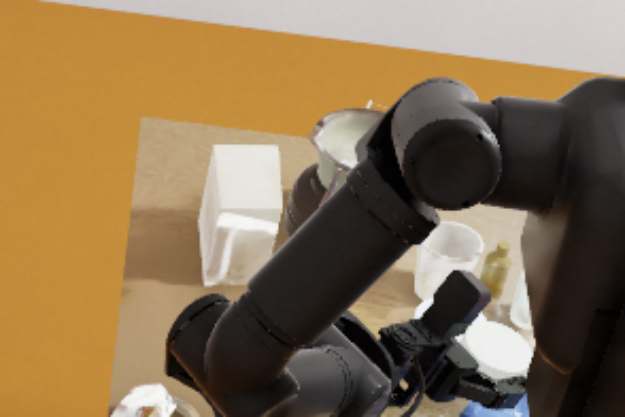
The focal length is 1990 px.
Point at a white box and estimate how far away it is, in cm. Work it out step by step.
Position in the image: (243, 173)
Opposite edges: (240, 144), (240, 284)
Span in pixels = 284 − 144 = 140 px
True span ≈ 18.1 cm
Depth = focal length × true span / span in pixels = 1990 × 18.1 / 140 = 257.3 cm
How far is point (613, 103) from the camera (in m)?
1.741
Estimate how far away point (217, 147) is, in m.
2.575
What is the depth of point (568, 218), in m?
1.695
